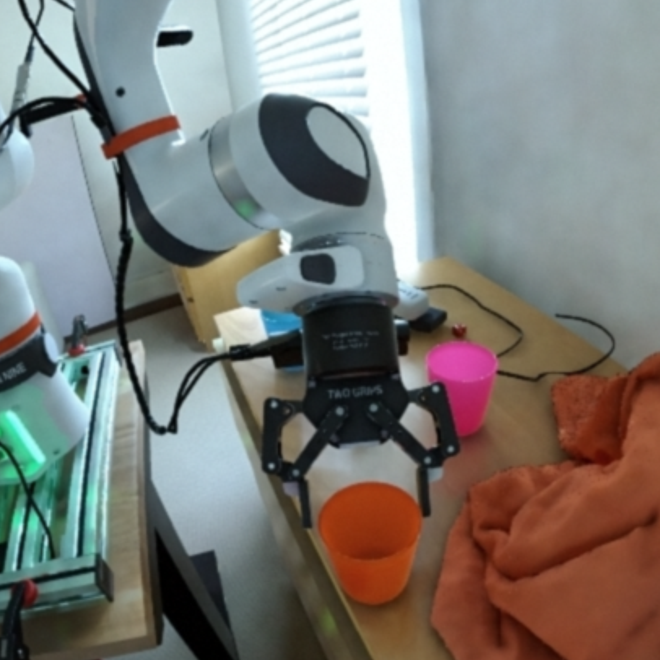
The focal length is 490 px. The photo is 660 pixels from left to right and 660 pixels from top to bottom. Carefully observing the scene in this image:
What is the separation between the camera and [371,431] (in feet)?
1.198

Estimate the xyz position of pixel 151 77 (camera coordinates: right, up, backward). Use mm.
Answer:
(-145, 210, -351)

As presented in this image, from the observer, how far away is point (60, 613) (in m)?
0.385

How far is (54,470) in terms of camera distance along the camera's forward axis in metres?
0.556

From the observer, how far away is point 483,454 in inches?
19.51

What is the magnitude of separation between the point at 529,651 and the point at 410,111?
39.87 inches

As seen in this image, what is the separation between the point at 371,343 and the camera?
35.7 centimetres

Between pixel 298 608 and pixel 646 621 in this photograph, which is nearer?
pixel 646 621

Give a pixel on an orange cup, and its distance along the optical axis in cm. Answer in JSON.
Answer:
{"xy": [381, 563], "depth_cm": 30.5}

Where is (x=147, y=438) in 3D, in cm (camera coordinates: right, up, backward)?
(-29.3, -16.6, -73.3)

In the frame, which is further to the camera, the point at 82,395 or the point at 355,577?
the point at 82,395

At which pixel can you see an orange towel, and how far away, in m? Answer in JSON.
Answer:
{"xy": [584, 600], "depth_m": 0.261}

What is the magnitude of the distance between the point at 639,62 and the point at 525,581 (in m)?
0.598

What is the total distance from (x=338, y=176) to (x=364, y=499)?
0.807ft

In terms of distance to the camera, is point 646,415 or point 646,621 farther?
point 646,415

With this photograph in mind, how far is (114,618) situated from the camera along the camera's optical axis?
0.384m

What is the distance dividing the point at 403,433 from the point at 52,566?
37.1cm

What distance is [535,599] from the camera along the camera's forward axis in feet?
0.928

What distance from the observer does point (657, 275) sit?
549mm
